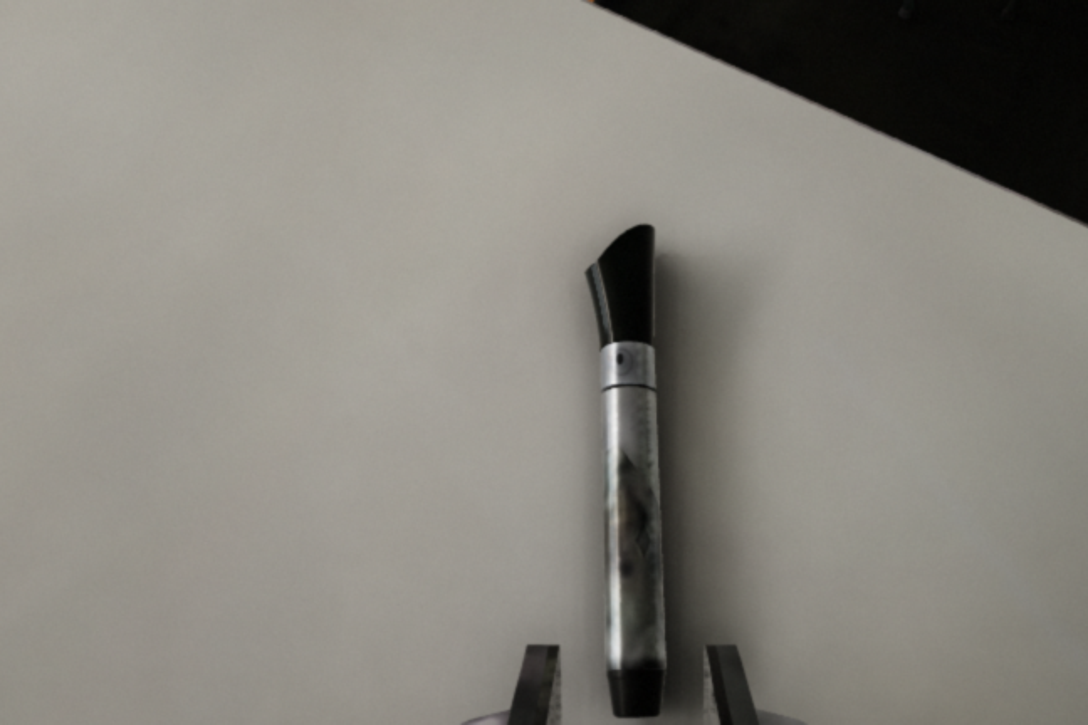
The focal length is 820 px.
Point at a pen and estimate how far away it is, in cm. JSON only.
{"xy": [630, 601], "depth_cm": 20.5}
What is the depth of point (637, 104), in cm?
28.1
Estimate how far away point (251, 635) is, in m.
0.218
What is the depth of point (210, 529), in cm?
22.8
